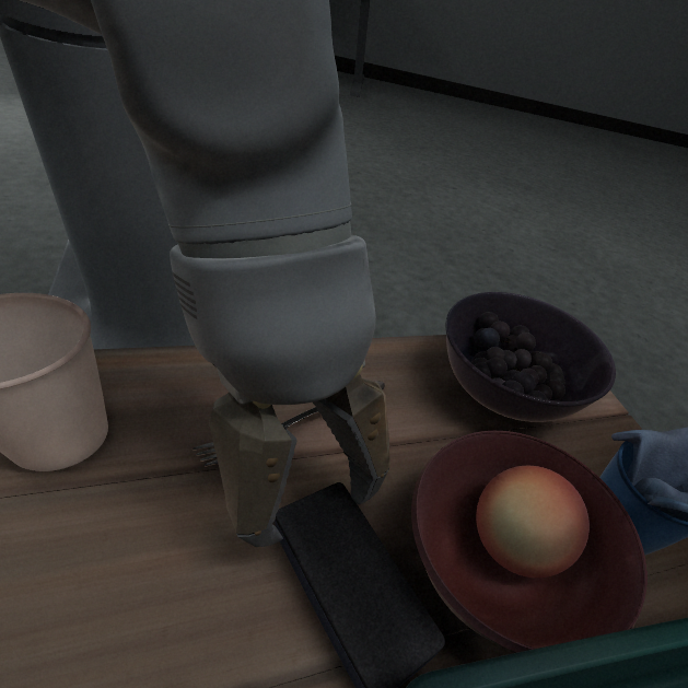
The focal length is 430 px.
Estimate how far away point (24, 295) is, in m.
0.277
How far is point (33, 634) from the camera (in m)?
0.233
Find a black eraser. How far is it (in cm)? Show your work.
Location: (396, 620)
Opposite edges: (310, 494), (408, 679)
Span in pixels = √((408 − 310)² + (679 − 494)²) = 209 px
Physical span ≈ 12.2 cm
Depth = focal length × physical span ÷ span in pixels = 430 × 12.2 ÷ 209 = 25.1 cm
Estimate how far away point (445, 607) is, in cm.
28.2
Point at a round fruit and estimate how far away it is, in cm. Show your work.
Location: (554, 522)
Opposite edges: (494, 559), (570, 483)
Span in pixels = √((570 − 494)² + (559 − 483)²) = 107 px
Physical span ≈ 7.1 cm
Depth = focal length × physical span ÷ span in pixels = 430 × 7.1 ÷ 107 = 28.5 cm
